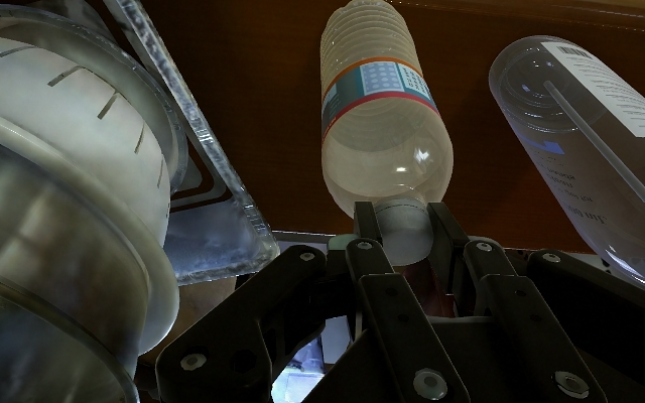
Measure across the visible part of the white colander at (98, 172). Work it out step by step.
Real span ≈ 18.2 cm
Endpoints: (13, 40), (179, 296)
Span in the image = √((179 − 13)² + (296 − 40)²) = 305 px
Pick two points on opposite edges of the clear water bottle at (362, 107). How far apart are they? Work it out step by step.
Real span ≈ 5.7 cm
Endpoints: (321, 113), (432, 98)
Span in the image = √((432 − 321)² + (113 − 98)²) = 112 px
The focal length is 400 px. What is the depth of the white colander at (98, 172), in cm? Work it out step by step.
Depth = focal length × real span / span in the image = 400 × 18.2 / 305 = 23.9 cm
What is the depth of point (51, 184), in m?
0.19
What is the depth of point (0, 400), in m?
0.29
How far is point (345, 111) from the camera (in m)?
0.19
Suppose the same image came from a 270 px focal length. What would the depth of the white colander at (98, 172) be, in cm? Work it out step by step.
Depth = focal length × real span / span in the image = 270 × 18.2 / 305 = 16.1 cm
